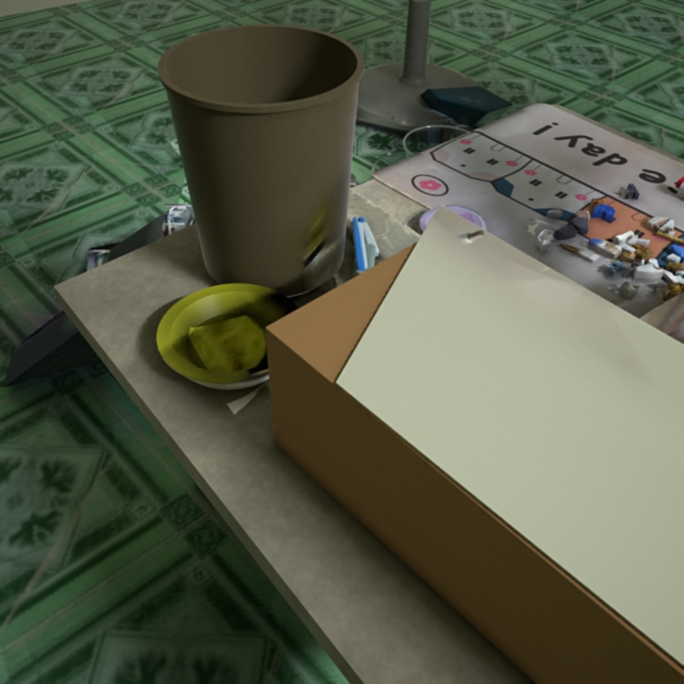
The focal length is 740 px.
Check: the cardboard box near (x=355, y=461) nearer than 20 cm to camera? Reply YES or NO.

NO

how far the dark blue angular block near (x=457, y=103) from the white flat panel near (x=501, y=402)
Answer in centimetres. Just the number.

101.7

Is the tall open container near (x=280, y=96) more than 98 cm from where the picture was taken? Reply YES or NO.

NO

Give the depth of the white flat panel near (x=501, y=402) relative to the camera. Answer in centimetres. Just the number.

39.1

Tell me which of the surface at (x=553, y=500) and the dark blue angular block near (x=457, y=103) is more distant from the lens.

dark blue angular block near (x=457, y=103)

